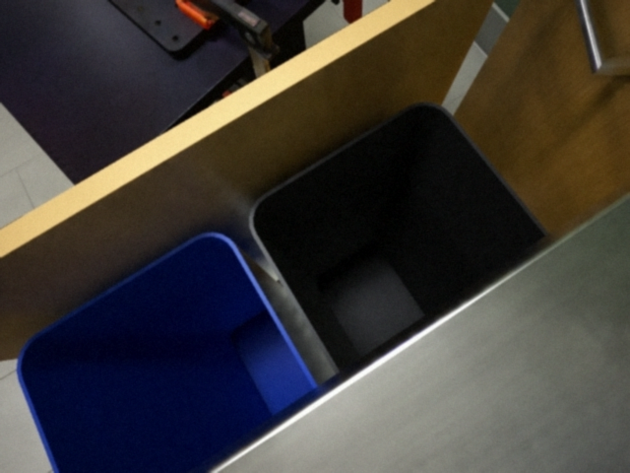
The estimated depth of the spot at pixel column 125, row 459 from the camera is 36.6 centimetres.
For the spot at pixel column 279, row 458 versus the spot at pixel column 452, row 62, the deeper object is the spot at pixel column 452, row 62.
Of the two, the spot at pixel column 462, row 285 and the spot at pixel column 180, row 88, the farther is the spot at pixel column 462, row 285.
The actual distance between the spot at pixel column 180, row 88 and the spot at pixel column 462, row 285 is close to 46.5 centimetres.
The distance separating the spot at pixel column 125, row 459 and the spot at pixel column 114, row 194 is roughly 29.7 centimetres.
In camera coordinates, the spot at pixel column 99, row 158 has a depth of 31.2 centimetres.
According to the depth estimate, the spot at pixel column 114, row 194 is 23.9 centimetres from the camera.
